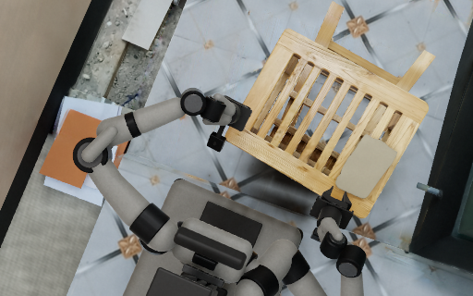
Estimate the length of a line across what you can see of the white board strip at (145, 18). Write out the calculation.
Real size ≈ 11.5 cm
Edges: (134, 13), (159, 25)
Apparent size = √((159 − 134)² + (25 − 13)²) = 28 px
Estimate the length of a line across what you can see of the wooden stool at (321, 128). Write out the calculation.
Real size ≈ 37.5 cm
Edges: (293, 179), (358, 65)
Apparent size = √((358 − 293)² + (179 − 65)²) = 131 px
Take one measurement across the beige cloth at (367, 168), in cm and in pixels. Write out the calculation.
Real size ≈ 10.7 cm
Edges: (349, 156), (380, 178)
Apparent size = √((380 − 349)² + (178 − 156)²) = 38 px
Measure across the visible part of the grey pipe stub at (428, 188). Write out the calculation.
Real size ≈ 9.3 cm
Edges: (416, 184), (442, 194)
Apparent size = √((442 − 416)² + (194 − 184)²) = 28 px
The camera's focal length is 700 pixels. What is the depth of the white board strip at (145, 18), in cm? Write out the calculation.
Distance from the camera = focal length × real size / apparent size = 700 × 11.5 / 28 = 287.5 cm
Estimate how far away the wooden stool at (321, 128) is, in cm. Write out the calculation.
Distance from the camera = focal length × real size / apparent size = 700 × 37.5 / 131 = 200.4 cm
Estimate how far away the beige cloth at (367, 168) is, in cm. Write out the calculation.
Distance from the camera = focal length × real size / apparent size = 700 × 10.7 / 38 = 197.1 cm
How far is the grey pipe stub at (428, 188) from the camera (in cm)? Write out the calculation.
Distance from the camera = focal length × real size / apparent size = 700 × 9.3 / 28 = 232.5 cm
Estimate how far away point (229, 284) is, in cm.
227.5
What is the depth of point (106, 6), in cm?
270.9
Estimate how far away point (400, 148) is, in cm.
197.8
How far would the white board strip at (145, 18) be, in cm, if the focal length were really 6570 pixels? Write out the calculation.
Distance from the camera = focal length × real size / apparent size = 6570 × 11.5 / 28 = 2698.4 cm
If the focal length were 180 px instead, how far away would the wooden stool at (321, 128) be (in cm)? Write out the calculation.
Distance from the camera = focal length × real size / apparent size = 180 × 37.5 / 131 = 51.5 cm
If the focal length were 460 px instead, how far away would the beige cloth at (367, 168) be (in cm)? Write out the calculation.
Distance from the camera = focal length × real size / apparent size = 460 × 10.7 / 38 = 129.5 cm
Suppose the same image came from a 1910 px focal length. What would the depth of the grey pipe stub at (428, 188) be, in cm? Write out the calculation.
Distance from the camera = focal length × real size / apparent size = 1910 × 9.3 / 28 = 634.4 cm
